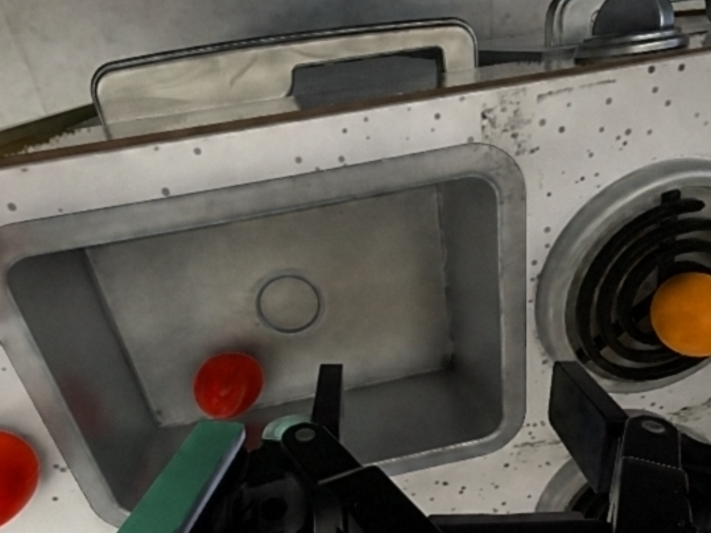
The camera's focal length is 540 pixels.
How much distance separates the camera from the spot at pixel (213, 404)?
Approximately 30.9 cm

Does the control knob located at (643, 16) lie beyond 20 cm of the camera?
Yes

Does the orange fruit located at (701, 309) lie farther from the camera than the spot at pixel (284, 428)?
Yes

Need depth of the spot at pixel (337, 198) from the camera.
Approximately 24.6 cm

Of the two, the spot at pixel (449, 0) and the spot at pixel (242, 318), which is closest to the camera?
The spot at pixel (242, 318)

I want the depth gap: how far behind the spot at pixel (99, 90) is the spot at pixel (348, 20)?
Approximately 40.3 cm

